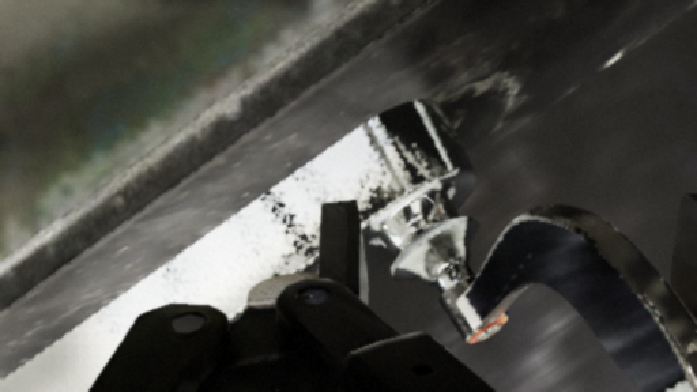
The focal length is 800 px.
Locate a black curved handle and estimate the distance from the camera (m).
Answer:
(602, 255), 0.139 m

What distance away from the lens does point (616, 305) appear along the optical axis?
0.14 meters

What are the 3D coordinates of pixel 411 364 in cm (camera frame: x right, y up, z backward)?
(0.8, -2.0, -9.6)

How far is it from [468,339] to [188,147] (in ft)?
0.31

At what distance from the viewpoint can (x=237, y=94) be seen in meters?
0.21

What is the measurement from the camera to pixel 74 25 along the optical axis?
23.6 cm

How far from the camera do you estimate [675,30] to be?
0.30 metres

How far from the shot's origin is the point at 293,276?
13.8 cm

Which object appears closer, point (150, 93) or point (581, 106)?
point (150, 93)

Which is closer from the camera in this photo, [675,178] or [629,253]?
[629,253]

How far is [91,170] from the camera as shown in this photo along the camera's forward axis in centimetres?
22.3

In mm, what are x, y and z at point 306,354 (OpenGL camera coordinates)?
(-6, -22, -112)

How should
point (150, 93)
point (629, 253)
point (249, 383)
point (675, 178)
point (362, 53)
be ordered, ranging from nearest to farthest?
point (249, 383) → point (629, 253) → point (362, 53) → point (150, 93) → point (675, 178)

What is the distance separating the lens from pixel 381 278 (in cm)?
30.8

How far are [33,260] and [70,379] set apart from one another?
4.7 centimetres

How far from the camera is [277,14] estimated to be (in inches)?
8.52

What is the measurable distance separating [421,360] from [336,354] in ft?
0.04
